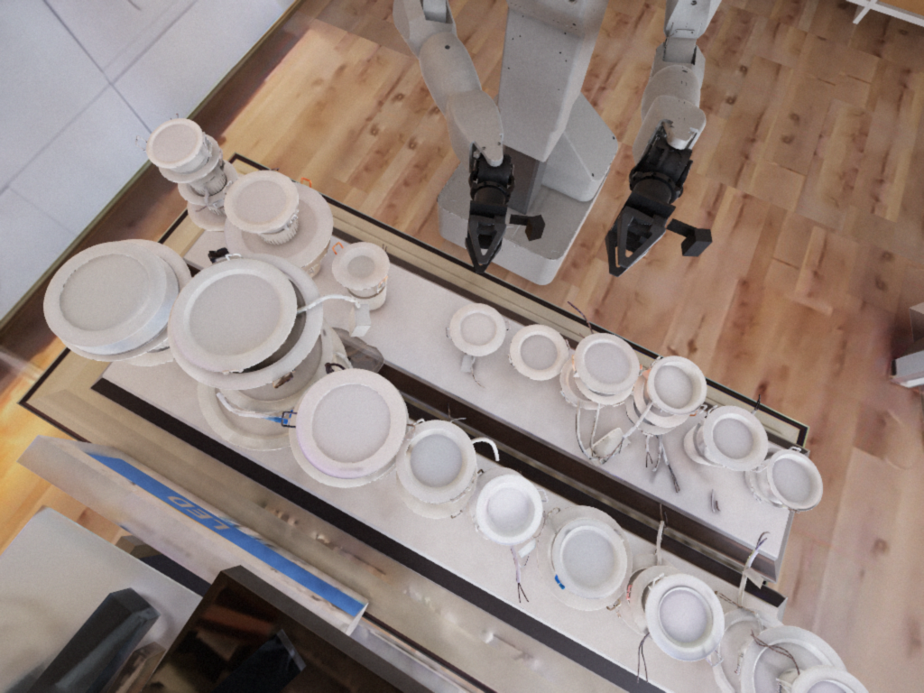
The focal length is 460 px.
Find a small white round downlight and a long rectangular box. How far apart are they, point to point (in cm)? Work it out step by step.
Small white round downlight: at (480, 333), depth ≈ 76.1 cm
Long rectangular box: at (93, 485), depth ≈ 63.6 cm
Difference in the image plane ≈ 58.5 cm
Depth difference = 76.1 − 63.6 = 12.5 cm
Total distance = √(difference in the image plane² + depth difference²) = √(58.5² + 12.5²) = 59.8 cm
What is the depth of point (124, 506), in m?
0.63
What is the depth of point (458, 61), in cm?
90.2
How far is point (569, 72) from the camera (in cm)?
106.0
